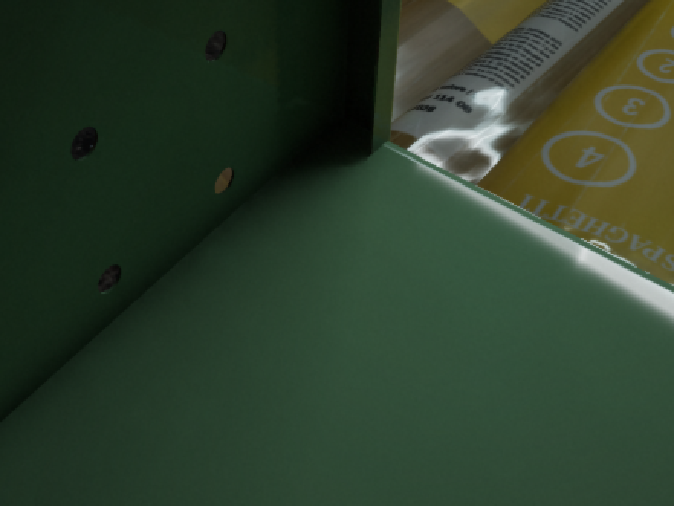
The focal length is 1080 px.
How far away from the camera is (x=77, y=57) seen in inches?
5.85

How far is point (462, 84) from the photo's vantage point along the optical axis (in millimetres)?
359

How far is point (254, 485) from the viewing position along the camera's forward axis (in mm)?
165

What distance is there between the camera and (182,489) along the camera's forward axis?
16.4 centimetres

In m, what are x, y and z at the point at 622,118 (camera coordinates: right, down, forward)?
(0.087, -0.041, 0.328)

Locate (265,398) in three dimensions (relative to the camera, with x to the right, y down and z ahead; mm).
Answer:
(-12, 24, 176)

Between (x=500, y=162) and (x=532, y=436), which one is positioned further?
(x=500, y=162)

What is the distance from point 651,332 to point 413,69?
0.22 metres

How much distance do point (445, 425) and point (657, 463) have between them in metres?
0.03

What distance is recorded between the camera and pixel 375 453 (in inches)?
6.70

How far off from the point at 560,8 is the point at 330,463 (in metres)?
0.27

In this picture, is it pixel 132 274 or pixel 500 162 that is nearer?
pixel 132 274

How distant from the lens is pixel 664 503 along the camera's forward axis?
167 mm

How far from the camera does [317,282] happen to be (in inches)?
7.62

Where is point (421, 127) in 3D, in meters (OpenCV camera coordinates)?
(0.027, -0.040, 0.344)

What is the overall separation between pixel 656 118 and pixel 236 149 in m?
0.18

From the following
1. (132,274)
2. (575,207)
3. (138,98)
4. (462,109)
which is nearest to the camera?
(138,98)

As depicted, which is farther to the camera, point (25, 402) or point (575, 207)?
point (575, 207)

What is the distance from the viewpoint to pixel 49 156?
0.503ft

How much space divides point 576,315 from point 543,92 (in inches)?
7.22

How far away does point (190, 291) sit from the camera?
7.51 inches

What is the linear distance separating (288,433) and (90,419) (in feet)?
0.10

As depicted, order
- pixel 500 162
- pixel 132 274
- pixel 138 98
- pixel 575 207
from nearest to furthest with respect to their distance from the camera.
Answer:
1. pixel 138 98
2. pixel 132 274
3. pixel 575 207
4. pixel 500 162
